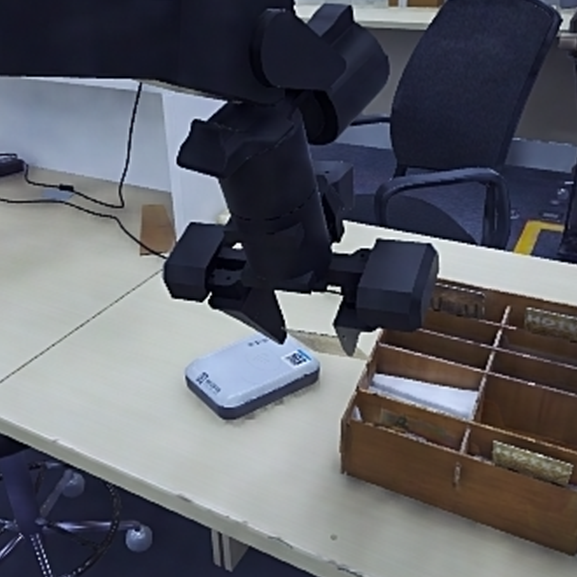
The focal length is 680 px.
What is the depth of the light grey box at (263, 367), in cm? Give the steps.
True span ~ 12.6 cm
Edge pixels: (197, 397), (304, 349)
Apparent span = sqrt((304 - 197)**2 + (397 - 349)**2) = 117 px
Depth = focal length * true span / apparent span = 680 * 12.6 / 117 = 73.2 cm
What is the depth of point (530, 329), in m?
0.59
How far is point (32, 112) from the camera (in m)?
1.30
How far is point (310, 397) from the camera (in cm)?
70.5
